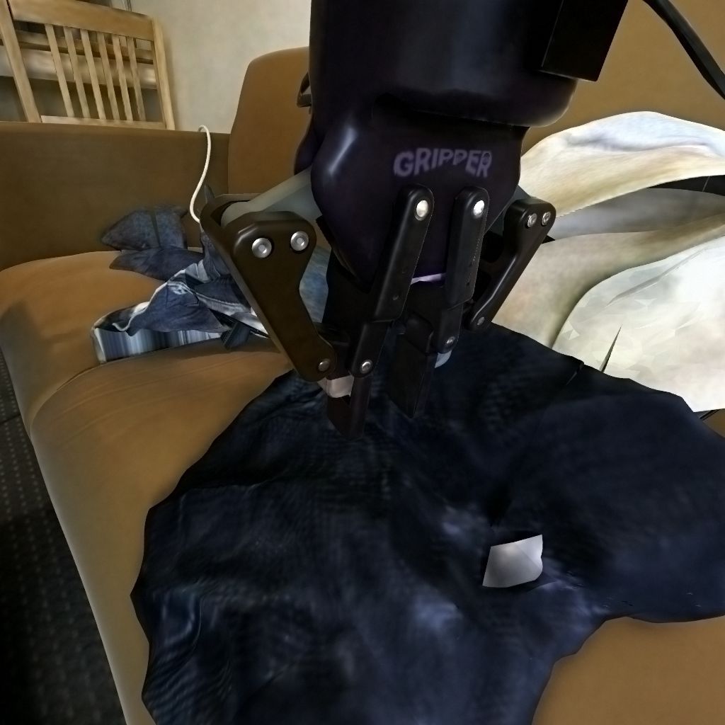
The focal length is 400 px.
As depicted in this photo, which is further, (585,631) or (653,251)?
(653,251)

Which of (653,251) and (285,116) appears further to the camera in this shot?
(285,116)

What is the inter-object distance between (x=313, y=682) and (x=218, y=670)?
5.0 centimetres

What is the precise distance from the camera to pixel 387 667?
6.09 inches

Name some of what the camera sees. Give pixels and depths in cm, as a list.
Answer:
- wooden seat (61, 12): 125.4 cm

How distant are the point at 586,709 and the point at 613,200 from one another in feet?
1.086

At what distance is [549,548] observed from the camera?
184 millimetres

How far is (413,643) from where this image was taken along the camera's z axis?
0.159m

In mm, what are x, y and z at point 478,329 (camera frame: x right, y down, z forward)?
(52, -15, 179)

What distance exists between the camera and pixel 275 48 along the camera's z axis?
109.1 centimetres

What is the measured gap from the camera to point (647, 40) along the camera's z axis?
417mm

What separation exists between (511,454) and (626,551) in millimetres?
59

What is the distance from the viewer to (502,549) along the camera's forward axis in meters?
0.190

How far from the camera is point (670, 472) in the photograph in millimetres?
172

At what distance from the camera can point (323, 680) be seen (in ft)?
0.482

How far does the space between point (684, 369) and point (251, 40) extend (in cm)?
139.5

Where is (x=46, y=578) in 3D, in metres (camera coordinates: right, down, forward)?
(-0.535, 0.365, 0.684)

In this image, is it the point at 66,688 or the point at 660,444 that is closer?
the point at 660,444
